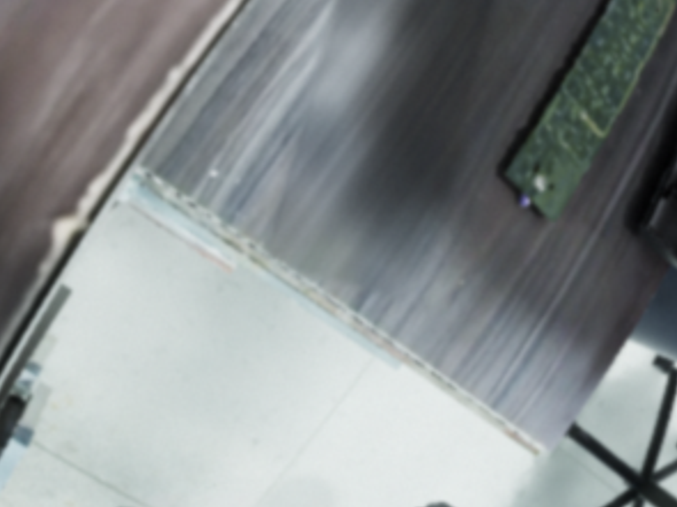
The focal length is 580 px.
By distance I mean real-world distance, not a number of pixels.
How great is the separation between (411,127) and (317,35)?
54mm

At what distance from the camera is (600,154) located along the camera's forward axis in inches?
10.69

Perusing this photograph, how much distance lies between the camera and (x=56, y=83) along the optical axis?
0.100 m

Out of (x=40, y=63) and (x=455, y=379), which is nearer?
(x=40, y=63)

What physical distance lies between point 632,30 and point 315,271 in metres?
0.203

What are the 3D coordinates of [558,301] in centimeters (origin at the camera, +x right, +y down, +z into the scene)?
(11.1, 2.3, 27.8)

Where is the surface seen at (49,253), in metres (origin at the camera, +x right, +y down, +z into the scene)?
(-0.057, 0.000, 0.105)

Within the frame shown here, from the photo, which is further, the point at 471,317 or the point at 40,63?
the point at 471,317

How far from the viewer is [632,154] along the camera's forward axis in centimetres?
27.8

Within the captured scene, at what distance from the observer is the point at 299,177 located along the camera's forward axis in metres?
0.229

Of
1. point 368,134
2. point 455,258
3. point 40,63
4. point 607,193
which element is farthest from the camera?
point 607,193

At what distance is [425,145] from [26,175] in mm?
175

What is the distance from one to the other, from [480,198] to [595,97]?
0.080m

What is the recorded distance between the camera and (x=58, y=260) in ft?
0.348

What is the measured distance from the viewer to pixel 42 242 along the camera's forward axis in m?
0.105

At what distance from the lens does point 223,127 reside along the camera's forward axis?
217 mm

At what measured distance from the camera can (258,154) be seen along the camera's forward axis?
223 mm
